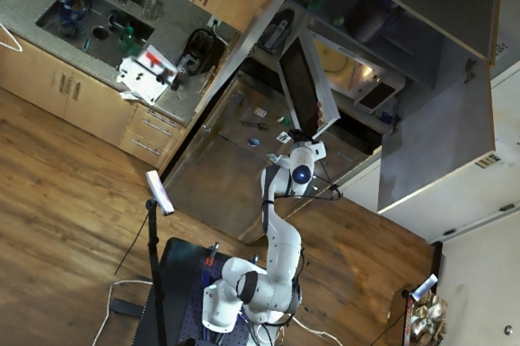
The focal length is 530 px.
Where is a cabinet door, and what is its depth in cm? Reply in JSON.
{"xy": [420, 140], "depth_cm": 223.3}
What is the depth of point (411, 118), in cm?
236.9
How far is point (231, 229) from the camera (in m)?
3.675
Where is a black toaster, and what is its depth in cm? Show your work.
Location: (189, 66)
Edges: (181, 73), (209, 31)
Span in the image = √((209 - 181)² + (73 - 31)²) = 50 px
Actual span ≈ 31.0 cm
Distance from the camera = focal length × actual span / span in the image = 530 × 31.0 / 50 = 328.6 cm
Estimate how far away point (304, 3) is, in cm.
219.8
